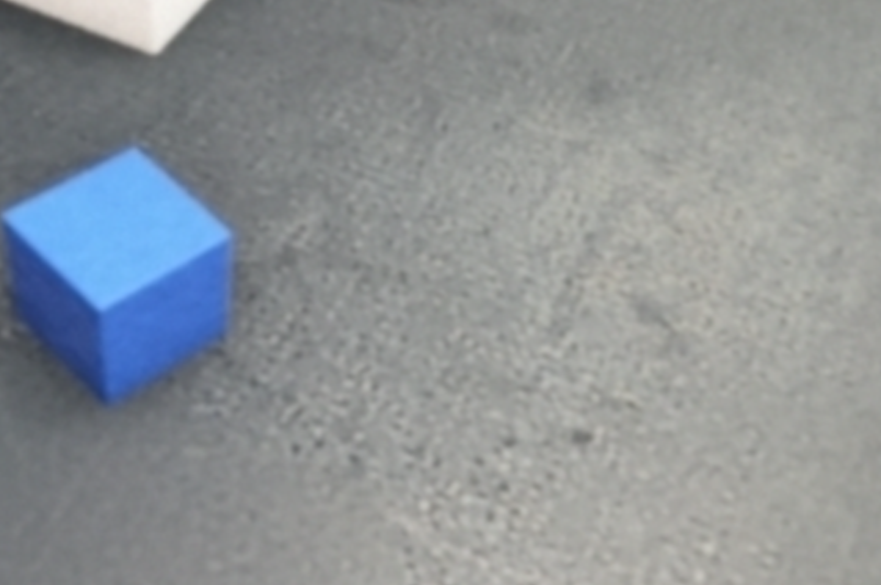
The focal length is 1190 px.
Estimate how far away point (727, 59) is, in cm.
32.3
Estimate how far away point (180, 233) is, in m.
0.216
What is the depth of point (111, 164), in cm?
22.3
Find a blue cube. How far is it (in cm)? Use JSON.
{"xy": [111, 280], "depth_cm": 20.7}
